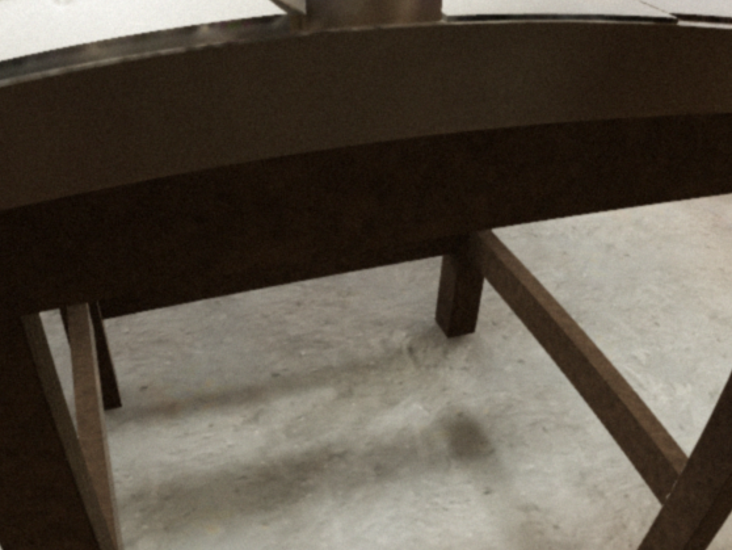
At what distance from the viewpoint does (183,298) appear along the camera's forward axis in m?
1.099

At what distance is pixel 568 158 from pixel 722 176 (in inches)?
5.19

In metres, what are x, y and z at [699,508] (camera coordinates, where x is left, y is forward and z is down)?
(-0.392, 0.735, 0.250)

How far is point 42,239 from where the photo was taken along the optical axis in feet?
0.909

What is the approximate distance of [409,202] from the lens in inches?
13.35

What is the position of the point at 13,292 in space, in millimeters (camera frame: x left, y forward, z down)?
(152, 284, 5)

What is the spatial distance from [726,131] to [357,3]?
0.281 meters

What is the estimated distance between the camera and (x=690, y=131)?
0.384 meters

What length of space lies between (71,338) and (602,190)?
2.566 feet

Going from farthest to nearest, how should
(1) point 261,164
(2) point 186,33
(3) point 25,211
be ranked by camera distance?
1. (1) point 261,164
2. (3) point 25,211
3. (2) point 186,33

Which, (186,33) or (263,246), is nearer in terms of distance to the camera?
(186,33)

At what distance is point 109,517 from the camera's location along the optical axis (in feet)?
2.273

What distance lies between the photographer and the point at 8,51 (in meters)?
0.193

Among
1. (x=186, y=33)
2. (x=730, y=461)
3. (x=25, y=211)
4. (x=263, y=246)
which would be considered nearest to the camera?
(x=186, y=33)

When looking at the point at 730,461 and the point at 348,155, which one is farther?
the point at 730,461

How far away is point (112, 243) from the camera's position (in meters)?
0.291

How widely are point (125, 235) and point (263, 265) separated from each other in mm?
66

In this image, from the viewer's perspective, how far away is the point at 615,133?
0.363 m

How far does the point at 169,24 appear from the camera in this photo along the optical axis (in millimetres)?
205

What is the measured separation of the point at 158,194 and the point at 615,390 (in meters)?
0.766

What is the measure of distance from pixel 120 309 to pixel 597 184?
33.82 inches

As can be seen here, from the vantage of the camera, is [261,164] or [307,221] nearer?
[261,164]

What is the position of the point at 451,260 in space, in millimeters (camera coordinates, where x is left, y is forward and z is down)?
(-153, 1276, -27)
